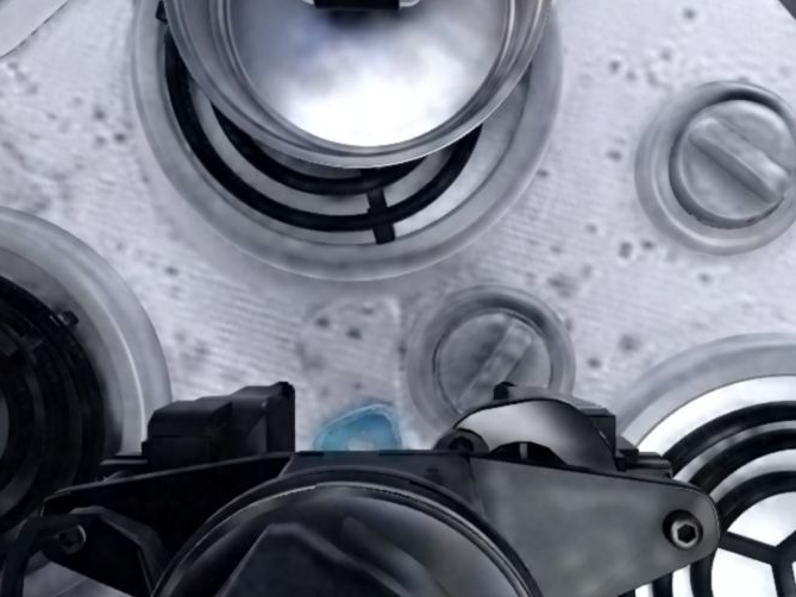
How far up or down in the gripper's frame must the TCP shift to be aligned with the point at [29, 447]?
0.017 m down

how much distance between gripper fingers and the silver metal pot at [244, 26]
about 0.122 m

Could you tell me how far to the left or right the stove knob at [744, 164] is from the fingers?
0.097 m to the right

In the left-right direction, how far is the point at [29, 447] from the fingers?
0.116 m to the left

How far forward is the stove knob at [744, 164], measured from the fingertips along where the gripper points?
about 0.031 m

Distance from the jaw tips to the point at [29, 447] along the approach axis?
about 0.054 m

